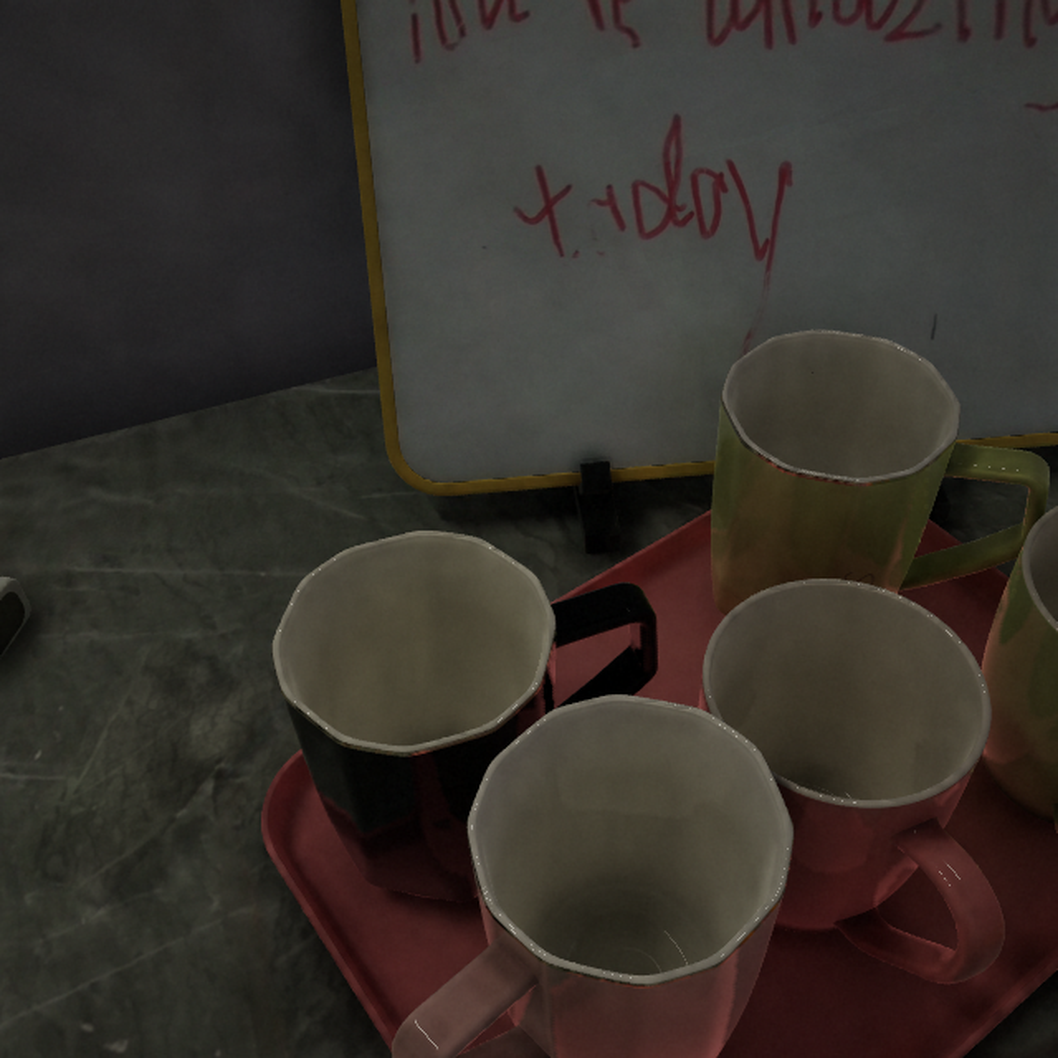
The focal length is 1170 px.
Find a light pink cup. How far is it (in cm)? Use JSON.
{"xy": [586, 900], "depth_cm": 39.2}
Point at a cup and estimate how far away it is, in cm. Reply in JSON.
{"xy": [789, 478], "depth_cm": 39.2}
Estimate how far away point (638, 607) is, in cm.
36.8
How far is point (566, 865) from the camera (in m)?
0.380
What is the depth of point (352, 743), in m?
0.321
